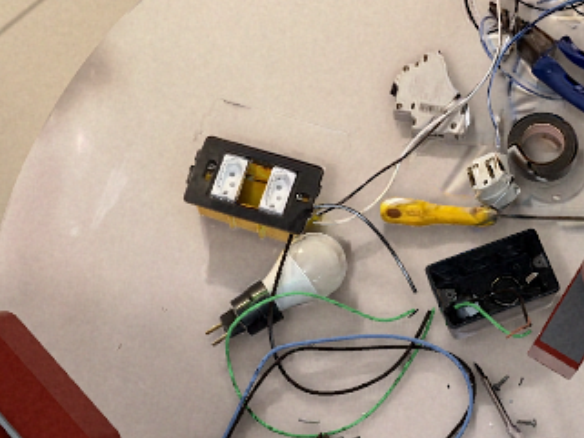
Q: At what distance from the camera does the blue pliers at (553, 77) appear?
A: 333 centimeters
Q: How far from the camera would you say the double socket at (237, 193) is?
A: 326 centimeters
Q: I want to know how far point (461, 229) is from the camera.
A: 330 centimeters
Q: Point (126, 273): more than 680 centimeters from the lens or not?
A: Nope
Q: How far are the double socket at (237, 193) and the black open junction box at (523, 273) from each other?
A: 27 centimeters
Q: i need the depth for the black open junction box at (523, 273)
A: 327 centimeters
